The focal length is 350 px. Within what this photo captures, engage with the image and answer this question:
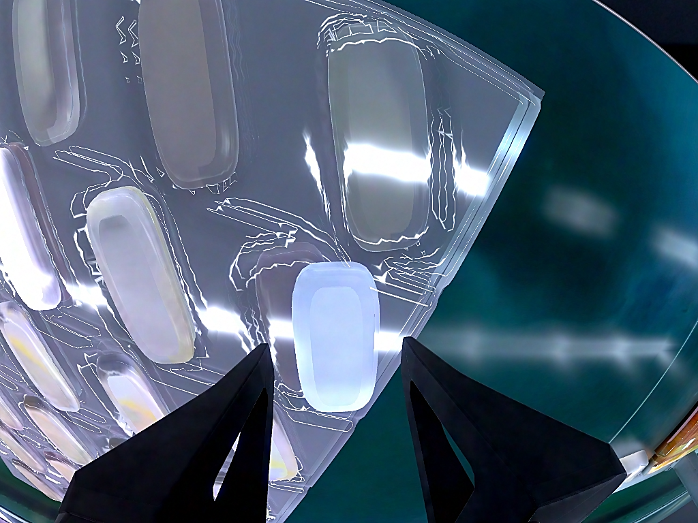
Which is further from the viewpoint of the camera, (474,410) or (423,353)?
(423,353)

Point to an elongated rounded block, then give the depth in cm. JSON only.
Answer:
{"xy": [116, 251], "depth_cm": 9.8}

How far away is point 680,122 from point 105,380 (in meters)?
0.296

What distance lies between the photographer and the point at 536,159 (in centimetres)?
11.5

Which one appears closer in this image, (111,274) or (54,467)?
(111,274)

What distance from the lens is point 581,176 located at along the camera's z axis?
0.119 m

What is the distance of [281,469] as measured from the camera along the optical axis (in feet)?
0.516

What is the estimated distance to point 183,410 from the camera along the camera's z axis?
0.203ft

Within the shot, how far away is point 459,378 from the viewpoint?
75 mm

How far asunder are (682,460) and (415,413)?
26.29 inches

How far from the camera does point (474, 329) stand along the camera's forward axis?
0.489 ft

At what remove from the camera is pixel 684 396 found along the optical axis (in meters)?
0.223

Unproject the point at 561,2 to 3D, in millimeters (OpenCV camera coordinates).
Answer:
(77, -95, 87)

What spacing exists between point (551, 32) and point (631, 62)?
0.044m

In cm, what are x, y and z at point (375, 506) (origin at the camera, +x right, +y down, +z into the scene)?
(2.1, 19.3, 22.9)

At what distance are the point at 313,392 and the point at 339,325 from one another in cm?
3.5

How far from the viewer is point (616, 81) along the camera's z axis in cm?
10.0

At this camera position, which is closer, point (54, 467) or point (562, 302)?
point (562, 302)
